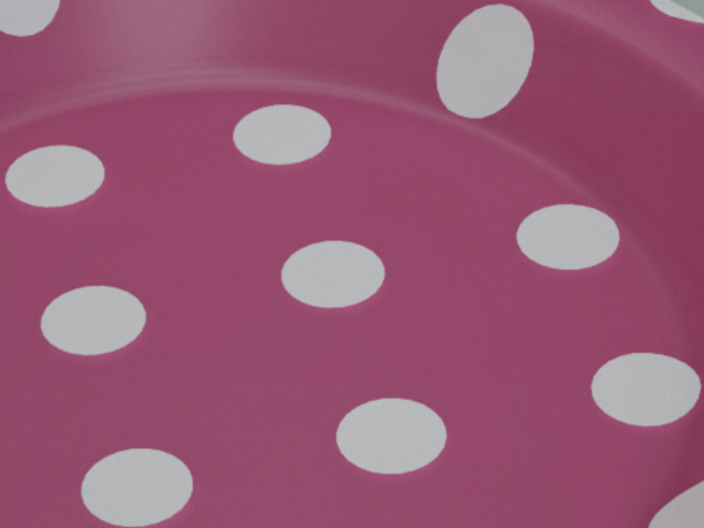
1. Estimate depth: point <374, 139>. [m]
0.537 m
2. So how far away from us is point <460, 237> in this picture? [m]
0.516 m
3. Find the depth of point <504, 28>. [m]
0.542 m
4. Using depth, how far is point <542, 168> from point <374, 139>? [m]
0.030 m
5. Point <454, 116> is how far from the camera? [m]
0.540 m
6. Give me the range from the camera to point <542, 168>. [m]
0.529 m
